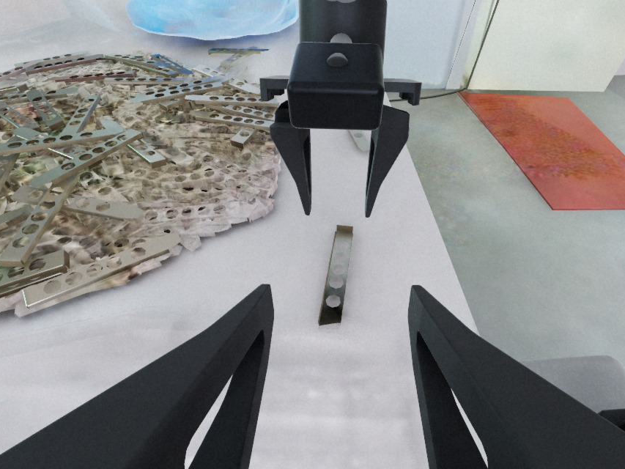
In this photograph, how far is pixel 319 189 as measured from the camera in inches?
15.44

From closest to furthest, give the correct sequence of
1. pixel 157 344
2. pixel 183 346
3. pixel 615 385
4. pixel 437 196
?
1. pixel 183 346
2. pixel 157 344
3. pixel 615 385
4. pixel 437 196

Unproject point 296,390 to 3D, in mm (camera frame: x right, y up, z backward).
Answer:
(-10, -103, -235)

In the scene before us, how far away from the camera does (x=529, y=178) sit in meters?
1.61

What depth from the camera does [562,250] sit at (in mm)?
1309

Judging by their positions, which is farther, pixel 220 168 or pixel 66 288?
pixel 220 168

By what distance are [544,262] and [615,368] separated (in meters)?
0.53

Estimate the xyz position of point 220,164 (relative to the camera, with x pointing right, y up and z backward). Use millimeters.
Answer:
(-104, 80, -413)

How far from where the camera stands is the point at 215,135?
44.0 centimetres

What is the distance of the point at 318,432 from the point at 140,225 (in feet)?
0.81

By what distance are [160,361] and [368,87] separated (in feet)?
0.41

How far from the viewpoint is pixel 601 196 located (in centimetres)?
150.0

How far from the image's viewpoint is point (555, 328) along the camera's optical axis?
42.80 inches

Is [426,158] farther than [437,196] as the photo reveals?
Yes

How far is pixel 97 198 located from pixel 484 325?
1123 millimetres

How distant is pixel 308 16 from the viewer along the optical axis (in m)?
0.21

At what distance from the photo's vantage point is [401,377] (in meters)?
0.24
